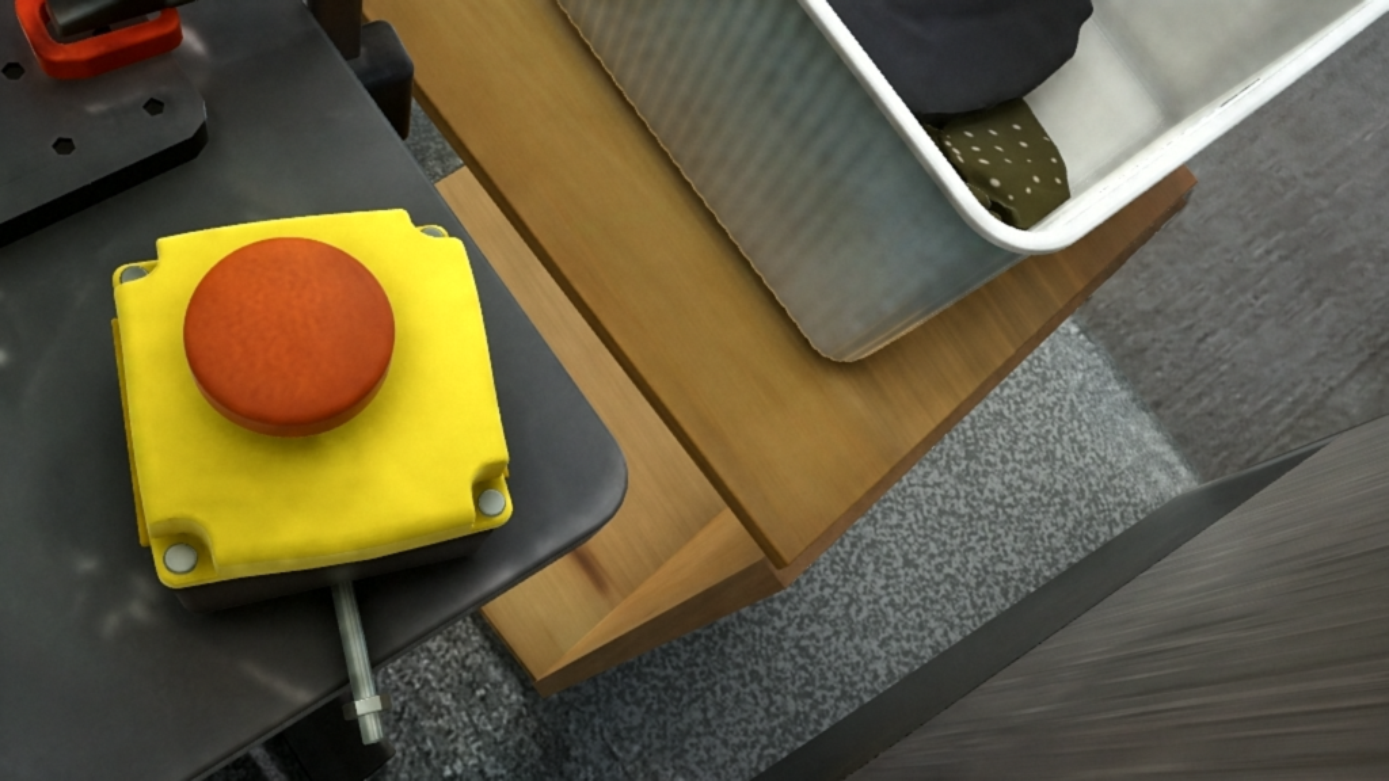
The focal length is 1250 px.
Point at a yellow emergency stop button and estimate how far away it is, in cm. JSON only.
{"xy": [251, 458], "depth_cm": 26.2}
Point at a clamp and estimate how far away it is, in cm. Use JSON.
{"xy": [60, 61], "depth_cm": 32.7}
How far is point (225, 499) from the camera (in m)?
0.26
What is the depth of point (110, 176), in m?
0.33
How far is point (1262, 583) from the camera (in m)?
0.77
